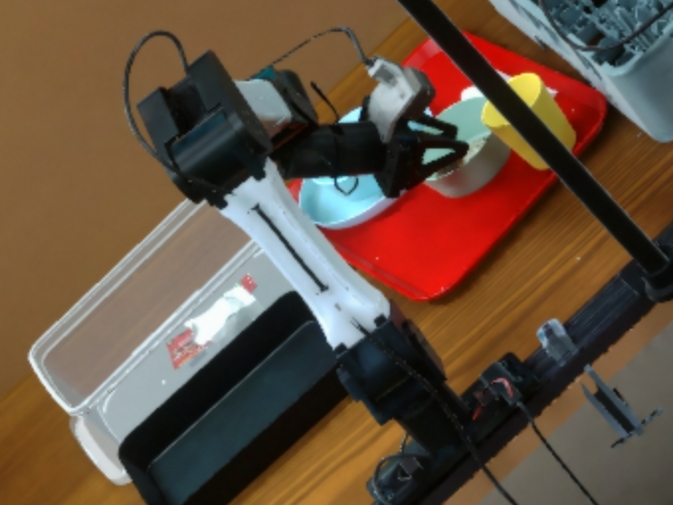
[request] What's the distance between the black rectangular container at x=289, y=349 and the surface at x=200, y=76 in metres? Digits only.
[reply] 0.53
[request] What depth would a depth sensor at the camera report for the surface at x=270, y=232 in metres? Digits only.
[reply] 3.46
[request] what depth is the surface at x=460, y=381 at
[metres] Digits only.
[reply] 3.68
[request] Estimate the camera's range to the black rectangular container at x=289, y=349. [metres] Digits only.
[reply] 3.92
